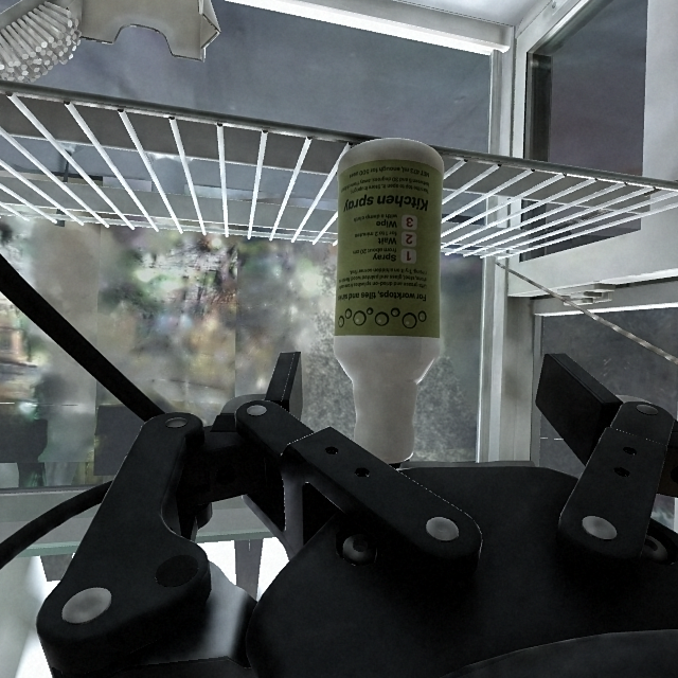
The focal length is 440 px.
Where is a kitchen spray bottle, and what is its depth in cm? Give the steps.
Pixel: (387, 342)
Opposite edges: (335, 299), (439, 301)
Apparent span = sqrt((439 - 335)^2 + (301 - 299)^2) = 104 px
Actual span ≈ 6.1 cm
Depth = focal length * actual span / apparent span = 440 * 6.1 / 104 = 25.8 cm
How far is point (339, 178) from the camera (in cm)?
27.0
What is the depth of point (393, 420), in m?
0.257
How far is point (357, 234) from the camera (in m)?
0.252
